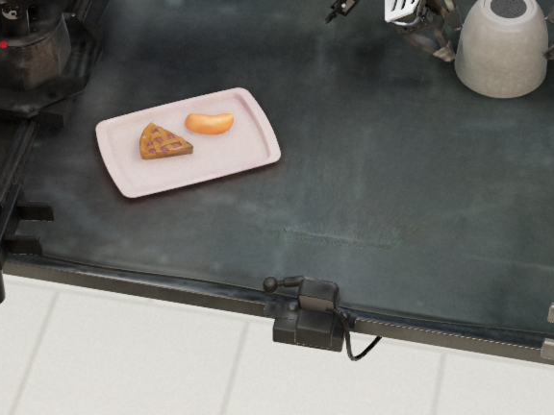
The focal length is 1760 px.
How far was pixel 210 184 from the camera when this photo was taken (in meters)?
2.254

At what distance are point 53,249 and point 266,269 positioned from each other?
0.874ft

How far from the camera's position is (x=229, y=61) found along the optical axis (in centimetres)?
241.6

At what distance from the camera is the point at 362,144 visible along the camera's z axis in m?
2.306

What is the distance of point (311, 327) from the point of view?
207.9 cm

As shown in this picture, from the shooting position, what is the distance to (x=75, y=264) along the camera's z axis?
7.091ft

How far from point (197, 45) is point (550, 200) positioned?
543 mm

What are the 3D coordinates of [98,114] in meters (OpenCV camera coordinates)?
(-0.238, -0.124, 2.342)

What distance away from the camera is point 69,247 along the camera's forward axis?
2.178m

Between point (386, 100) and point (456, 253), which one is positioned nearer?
point (456, 253)

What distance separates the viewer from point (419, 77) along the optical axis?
239.5 cm

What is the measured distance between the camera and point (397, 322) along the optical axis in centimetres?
210.2

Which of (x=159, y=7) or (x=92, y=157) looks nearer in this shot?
(x=92, y=157)

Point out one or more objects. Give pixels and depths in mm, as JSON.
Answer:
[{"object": "pie", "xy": [158, 137], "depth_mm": 2287}, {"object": "pink tray", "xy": [158, 174], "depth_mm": 2263}]

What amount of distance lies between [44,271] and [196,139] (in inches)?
11.25

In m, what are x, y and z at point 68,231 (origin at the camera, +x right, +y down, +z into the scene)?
(-0.261, 0.029, 2.198)

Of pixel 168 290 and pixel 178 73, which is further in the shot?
pixel 178 73

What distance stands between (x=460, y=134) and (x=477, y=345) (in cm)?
34.6
